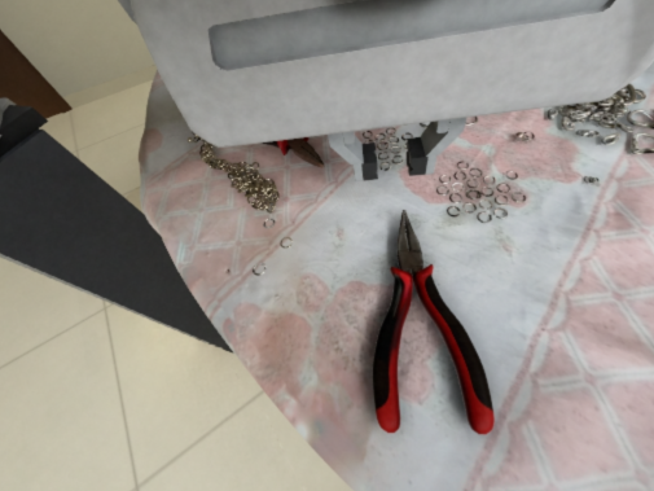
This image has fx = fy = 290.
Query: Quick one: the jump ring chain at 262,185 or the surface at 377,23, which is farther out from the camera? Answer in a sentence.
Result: I'd go with the jump ring chain at 262,185.
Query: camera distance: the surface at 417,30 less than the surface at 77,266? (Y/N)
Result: Y
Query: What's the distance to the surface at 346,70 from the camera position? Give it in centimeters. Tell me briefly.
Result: 10.8 centimeters, roughly.
